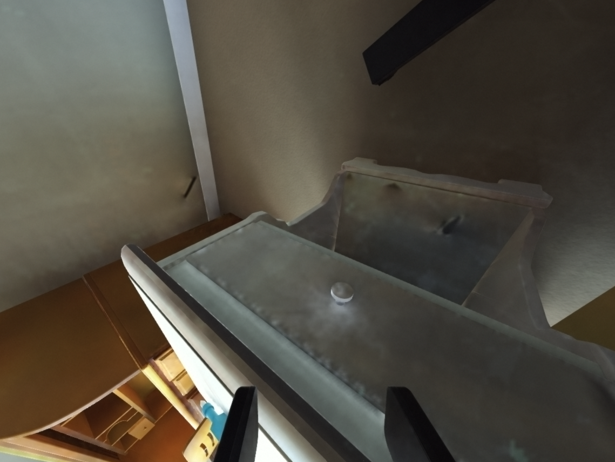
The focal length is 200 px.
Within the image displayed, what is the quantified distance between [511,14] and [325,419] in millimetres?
733

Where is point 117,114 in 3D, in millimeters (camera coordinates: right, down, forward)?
(-791, -480, 784)

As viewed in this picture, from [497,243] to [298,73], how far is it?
77.2 centimetres

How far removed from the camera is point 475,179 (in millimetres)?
567

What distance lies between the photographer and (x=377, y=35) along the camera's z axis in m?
0.552

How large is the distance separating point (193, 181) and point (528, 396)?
138.3 cm

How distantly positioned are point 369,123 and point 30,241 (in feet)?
4.348

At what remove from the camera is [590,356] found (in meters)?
0.199

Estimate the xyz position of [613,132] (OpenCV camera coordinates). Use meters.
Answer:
(0.580, -0.188, 0.429)

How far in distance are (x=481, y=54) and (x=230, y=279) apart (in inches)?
27.09

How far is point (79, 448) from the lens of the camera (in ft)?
2.663

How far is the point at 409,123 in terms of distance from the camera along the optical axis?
0.594m

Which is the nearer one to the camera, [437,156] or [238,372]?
[238,372]

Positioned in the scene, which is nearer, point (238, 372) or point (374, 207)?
point (238, 372)

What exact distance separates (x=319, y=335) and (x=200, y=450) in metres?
1.082

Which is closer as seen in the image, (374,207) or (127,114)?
(374,207)

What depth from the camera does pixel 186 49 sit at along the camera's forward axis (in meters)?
0.890

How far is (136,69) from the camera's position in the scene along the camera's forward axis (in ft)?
2.575

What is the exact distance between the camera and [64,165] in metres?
0.711

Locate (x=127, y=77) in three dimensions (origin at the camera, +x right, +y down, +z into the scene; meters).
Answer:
(-0.730, -0.618, 0.769)

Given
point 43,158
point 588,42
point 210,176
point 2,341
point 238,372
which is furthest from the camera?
point 210,176

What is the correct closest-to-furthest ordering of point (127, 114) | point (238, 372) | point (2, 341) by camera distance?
point (238, 372) → point (2, 341) → point (127, 114)

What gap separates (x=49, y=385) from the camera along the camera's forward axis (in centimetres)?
49.8
